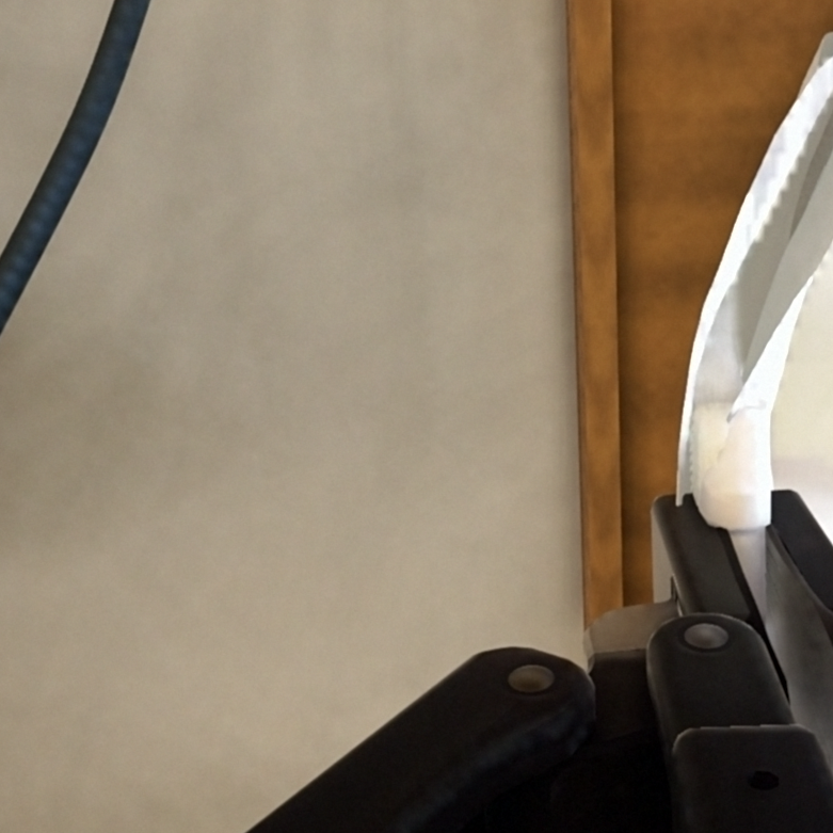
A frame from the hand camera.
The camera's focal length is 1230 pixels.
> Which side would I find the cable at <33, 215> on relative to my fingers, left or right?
left
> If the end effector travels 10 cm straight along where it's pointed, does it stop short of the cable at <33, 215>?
no
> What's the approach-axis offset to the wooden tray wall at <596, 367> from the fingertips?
0.130 m
